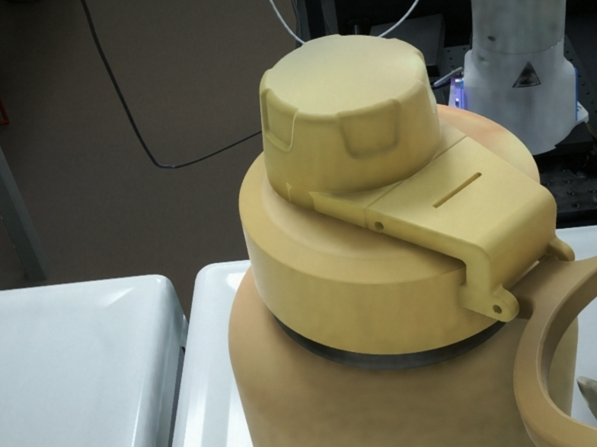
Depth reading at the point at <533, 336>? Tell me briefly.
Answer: Around 16.7 centimeters.
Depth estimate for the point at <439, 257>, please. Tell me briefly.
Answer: I'd estimate 18.3 centimeters.
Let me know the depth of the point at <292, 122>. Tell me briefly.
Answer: Somewhere near 19.0 centimeters.
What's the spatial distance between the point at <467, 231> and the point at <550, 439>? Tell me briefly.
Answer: About 4.5 centimeters apart.
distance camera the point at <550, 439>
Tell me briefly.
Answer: 15.1 centimeters from the camera.
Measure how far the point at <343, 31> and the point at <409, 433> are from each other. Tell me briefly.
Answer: Somewhere around 138.1 centimeters.
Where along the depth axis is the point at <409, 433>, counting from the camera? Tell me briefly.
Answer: Somewhere near 19.7 centimeters.
